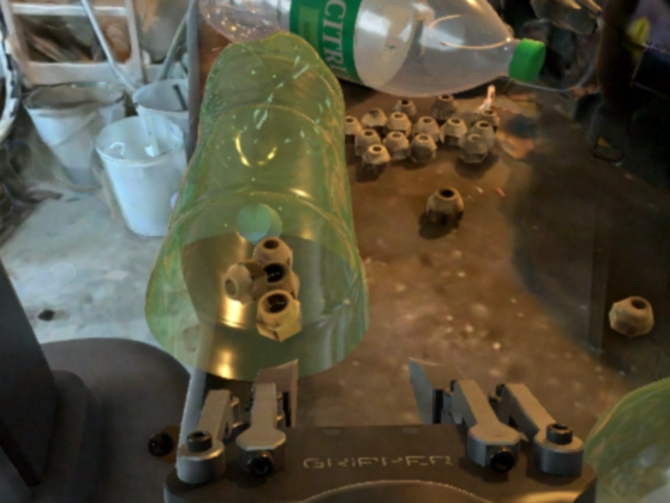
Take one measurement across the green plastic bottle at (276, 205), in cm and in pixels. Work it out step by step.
Actual size ≈ 9.6 cm
Edges: (169, 219), (350, 196)
Size in pixels = √((350 - 169)² + (219 - 196)²) = 182 px
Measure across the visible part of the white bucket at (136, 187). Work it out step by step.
Actual size ≈ 21.3 cm
Edges: (113, 188), (186, 159)
Size in pixels = √((186 - 113)² + (188 - 159)²) = 79 px
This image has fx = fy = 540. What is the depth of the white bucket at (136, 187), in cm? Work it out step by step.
Depth = focal length × actual size / size in pixels = 540 × 21.3 / 79 = 145.6 cm
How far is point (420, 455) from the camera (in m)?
0.124
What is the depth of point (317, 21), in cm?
46.9
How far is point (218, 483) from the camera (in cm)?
11.4
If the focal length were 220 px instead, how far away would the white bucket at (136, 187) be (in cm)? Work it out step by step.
Depth = focal length × actual size / size in pixels = 220 × 21.3 / 79 = 59.3 cm
